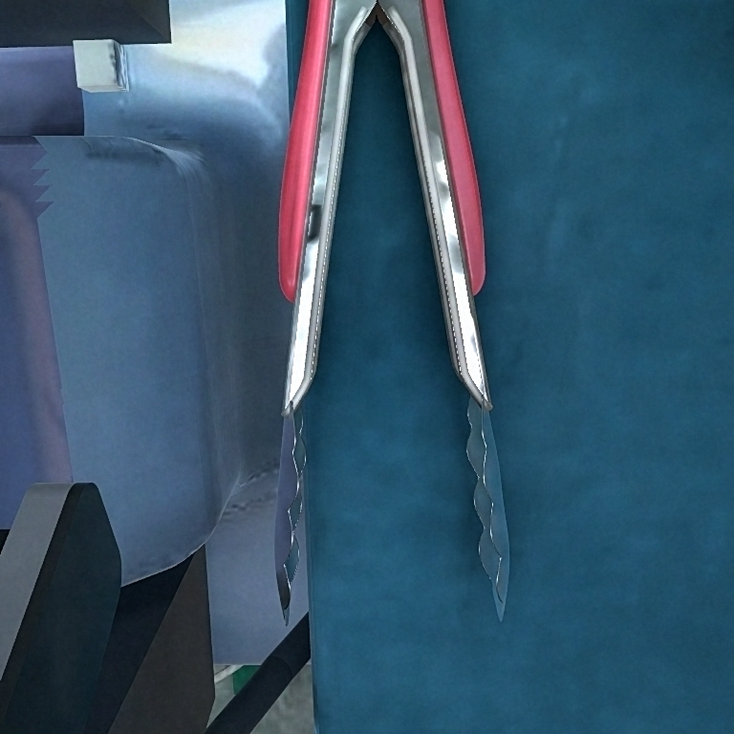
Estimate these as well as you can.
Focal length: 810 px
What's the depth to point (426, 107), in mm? 226 mm
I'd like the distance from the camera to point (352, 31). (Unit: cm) 22.2 cm
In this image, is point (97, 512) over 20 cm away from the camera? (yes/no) No
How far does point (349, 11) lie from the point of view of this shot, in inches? 8.7 in
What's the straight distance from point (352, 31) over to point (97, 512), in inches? 6.6 in
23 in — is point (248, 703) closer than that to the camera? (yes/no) Yes
